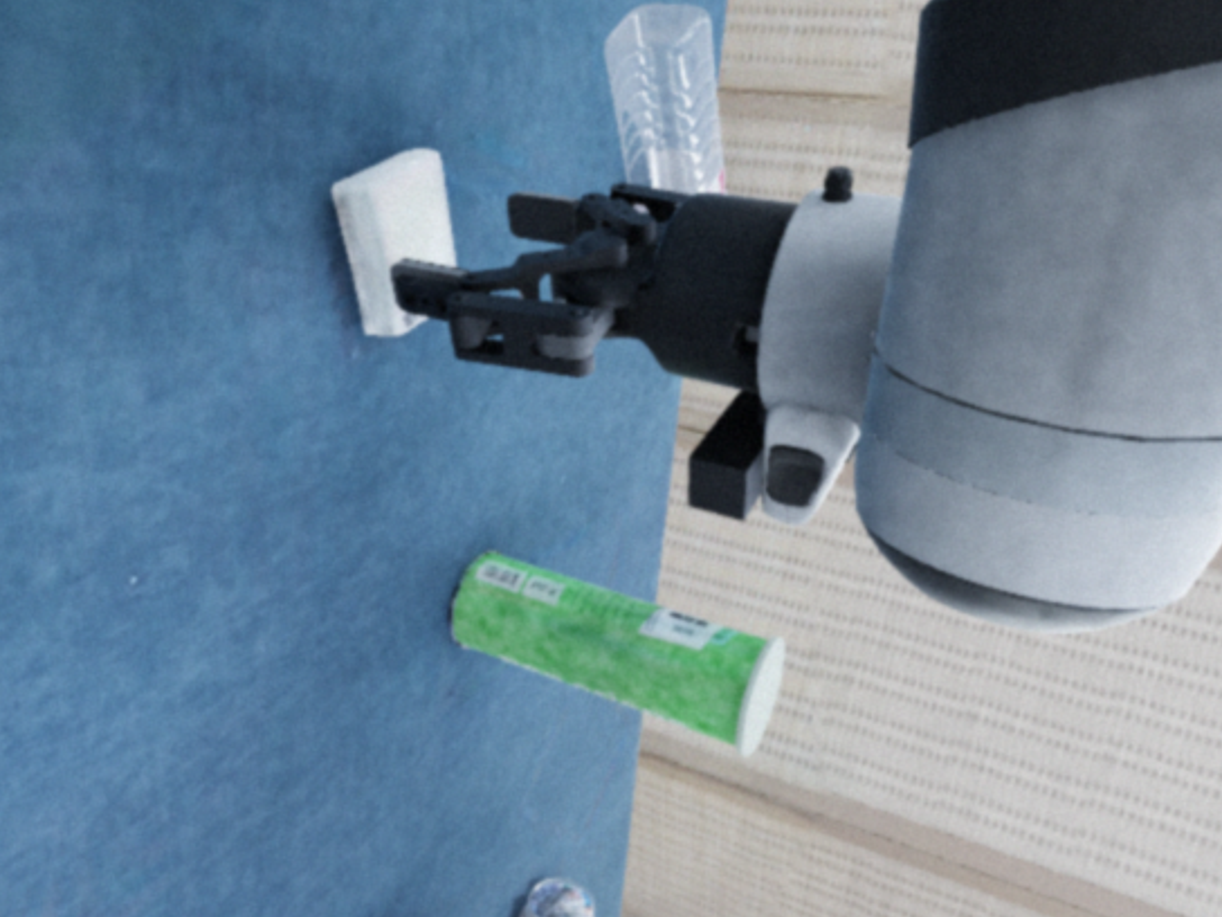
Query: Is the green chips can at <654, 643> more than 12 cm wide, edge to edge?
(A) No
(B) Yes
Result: A
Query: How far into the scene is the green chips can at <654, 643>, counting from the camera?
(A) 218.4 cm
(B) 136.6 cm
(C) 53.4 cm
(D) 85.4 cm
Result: C
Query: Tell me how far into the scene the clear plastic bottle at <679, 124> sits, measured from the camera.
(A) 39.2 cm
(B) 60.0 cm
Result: B
